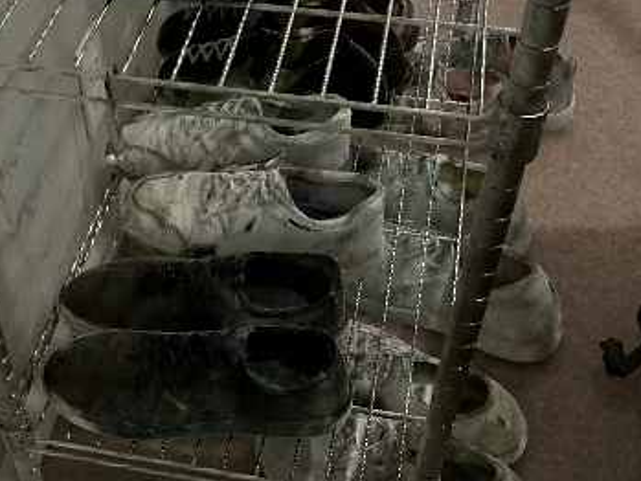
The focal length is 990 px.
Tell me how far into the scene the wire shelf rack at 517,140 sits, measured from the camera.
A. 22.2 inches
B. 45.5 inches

A

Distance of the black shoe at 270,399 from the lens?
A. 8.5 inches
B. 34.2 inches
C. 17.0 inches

B

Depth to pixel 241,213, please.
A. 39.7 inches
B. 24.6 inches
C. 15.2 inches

A

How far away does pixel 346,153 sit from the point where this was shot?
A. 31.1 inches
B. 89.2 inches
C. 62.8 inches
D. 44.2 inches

D

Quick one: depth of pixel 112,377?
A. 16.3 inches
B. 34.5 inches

B

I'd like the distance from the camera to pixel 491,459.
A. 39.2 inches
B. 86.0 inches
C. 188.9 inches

A

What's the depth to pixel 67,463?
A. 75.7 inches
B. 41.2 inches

B

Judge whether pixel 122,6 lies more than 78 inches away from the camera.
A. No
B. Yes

A

